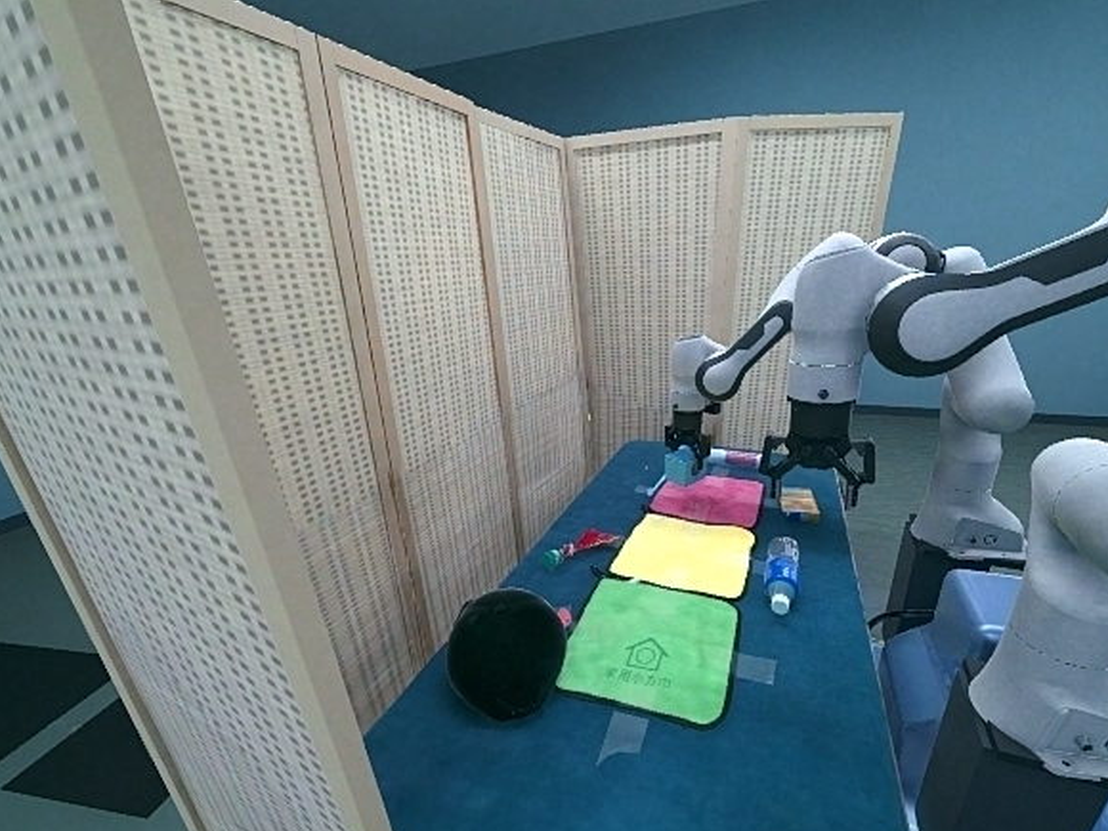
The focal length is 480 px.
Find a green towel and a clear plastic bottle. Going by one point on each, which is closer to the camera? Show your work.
Green towel: pixel (681, 675), depth ≈ 78.0 cm
Clear plastic bottle: pixel (780, 556), depth ≈ 97.9 cm
Compare the depths: 78.0 < 97.9
Closer: green towel
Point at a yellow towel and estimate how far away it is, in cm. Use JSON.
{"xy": [723, 574], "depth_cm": 102.3}
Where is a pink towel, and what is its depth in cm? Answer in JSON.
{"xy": [698, 503], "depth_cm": 132.1}
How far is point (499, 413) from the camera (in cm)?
144.6
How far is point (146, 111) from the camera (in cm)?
20.7
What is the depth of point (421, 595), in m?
1.18
